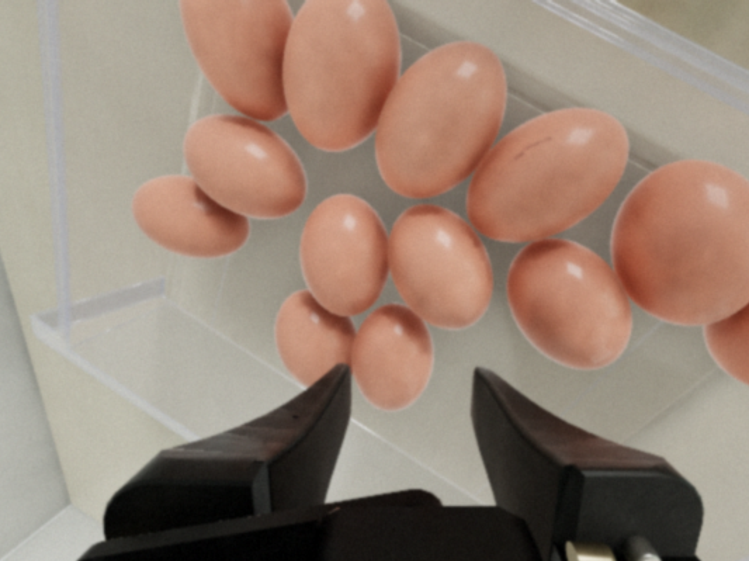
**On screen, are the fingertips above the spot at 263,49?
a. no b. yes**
a

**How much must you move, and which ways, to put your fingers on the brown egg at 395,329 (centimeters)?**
0.7cm left, 1.6cm up, 2.1cm forward.

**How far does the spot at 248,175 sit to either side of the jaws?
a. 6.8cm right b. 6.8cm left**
b

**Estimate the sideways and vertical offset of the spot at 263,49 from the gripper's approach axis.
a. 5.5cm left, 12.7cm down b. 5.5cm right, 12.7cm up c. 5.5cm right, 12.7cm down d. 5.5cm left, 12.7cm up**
d

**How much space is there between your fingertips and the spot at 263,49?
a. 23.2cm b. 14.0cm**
b

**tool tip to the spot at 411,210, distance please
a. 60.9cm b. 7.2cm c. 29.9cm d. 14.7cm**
b

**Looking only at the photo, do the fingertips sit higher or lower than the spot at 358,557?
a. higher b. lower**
a

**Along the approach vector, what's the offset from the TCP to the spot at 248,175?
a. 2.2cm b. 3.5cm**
a

